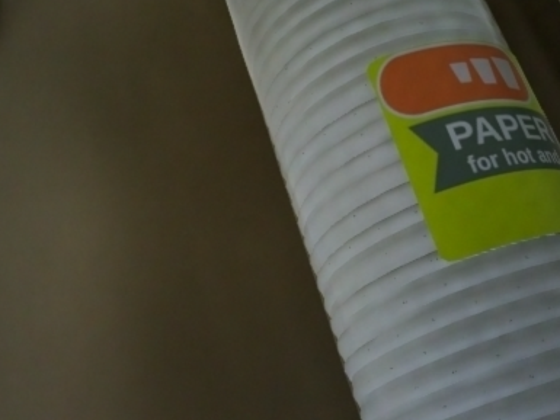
Which of the surface at <272, 352> and the surface at <522, 124> is the camera farther from?
=> The surface at <272, 352>
Which of the surface at <16, 221> and the surface at <533, 31> is the camera farther from?
=> The surface at <16, 221>
Which of the surface at <214, 28> and the surface at <224, 368> is the camera farther from?
=> The surface at <214, 28>
Could you work out the distance between the surface at <272, 352> and the surface at <224, 368>?
=> Approx. 1.2 cm
The surface at <70, 105> is how far from the camera?
=> Approx. 21.6 cm
